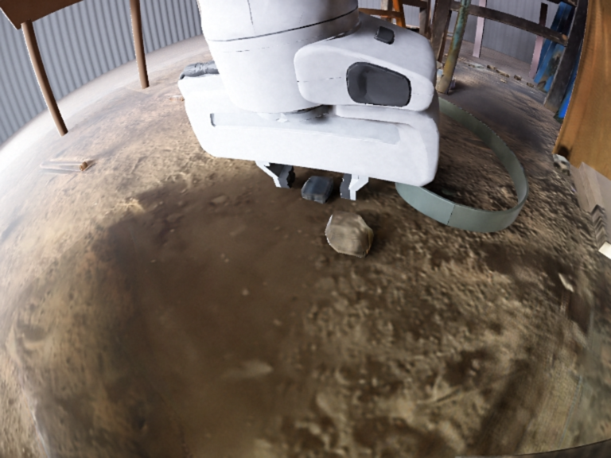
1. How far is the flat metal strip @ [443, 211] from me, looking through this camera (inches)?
8.4 in.
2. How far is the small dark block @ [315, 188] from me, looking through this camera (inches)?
10.0 in.
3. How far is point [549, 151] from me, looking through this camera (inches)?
12.6 in.
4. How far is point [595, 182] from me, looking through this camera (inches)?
9.2 in.
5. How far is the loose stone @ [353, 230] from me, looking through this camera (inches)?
7.9 in.
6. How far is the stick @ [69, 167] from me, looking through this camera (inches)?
14.4 in.
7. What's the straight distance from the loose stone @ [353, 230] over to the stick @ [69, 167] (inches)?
20.5 in.
